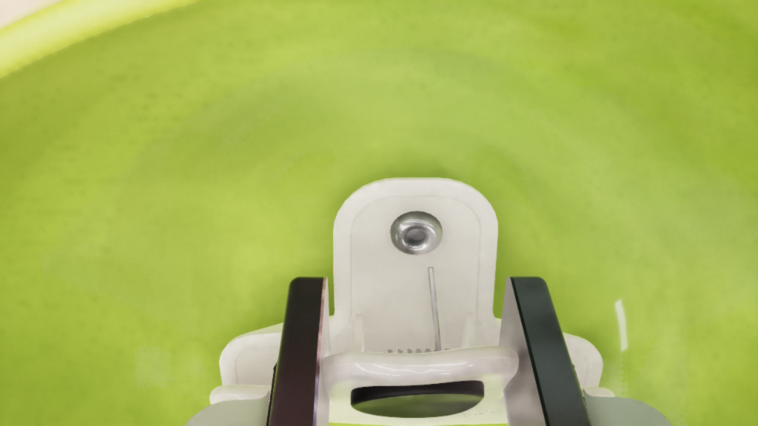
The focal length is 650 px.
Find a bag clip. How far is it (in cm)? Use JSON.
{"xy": [395, 322], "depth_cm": 14.4}
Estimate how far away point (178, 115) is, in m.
0.126
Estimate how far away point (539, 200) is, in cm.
15.4
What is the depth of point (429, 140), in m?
0.145
